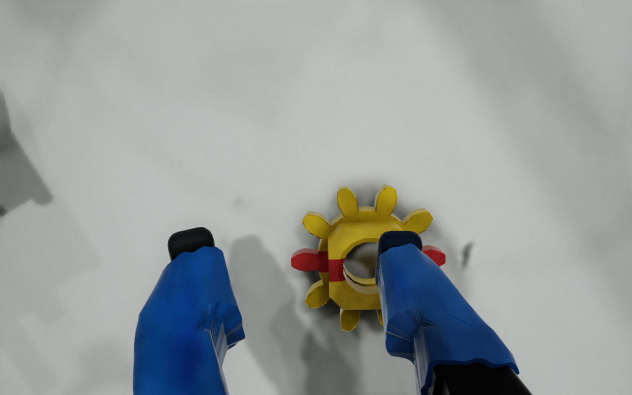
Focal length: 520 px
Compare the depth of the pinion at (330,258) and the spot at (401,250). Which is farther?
The pinion at (330,258)
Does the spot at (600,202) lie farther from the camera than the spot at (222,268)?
Yes
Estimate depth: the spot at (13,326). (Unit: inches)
6.9 inches
